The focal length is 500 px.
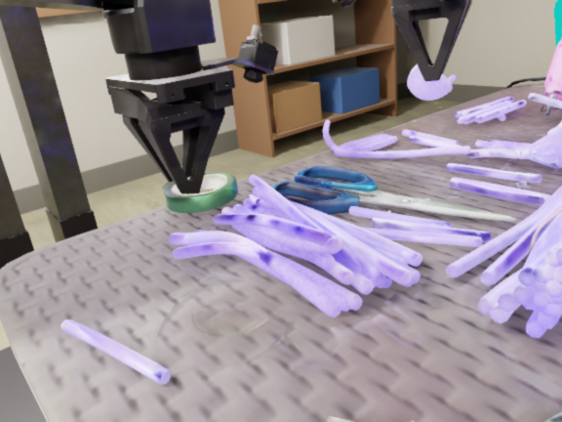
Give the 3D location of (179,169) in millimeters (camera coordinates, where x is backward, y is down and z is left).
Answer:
(-408, -34, 83)

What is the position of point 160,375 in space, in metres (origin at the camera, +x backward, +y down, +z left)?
(-0.219, 0.072, 0.053)

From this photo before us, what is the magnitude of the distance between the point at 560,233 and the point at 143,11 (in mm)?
283

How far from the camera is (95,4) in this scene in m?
0.33

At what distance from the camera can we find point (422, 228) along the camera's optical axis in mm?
324

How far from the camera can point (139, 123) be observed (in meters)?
0.38

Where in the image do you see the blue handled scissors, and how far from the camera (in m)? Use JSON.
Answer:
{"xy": [321, 189], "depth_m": 0.392}

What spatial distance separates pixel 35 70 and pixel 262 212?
48.3cm

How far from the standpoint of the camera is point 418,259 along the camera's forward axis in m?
0.28

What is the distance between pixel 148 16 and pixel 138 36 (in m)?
0.02

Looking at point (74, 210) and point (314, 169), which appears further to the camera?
point (74, 210)

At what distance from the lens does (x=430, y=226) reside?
1.060ft

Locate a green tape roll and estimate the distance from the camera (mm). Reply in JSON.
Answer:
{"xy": [178, 201], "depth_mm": 388}

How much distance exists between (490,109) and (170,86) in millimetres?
387

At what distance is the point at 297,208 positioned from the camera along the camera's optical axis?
1.040ft

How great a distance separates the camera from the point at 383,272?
0.26 m

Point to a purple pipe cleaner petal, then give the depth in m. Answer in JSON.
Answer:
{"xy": [351, 150], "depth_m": 0.492}

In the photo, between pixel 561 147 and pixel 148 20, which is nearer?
pixel 148 20

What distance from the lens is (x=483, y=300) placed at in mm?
233

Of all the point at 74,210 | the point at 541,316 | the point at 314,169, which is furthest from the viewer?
the point at 74,210
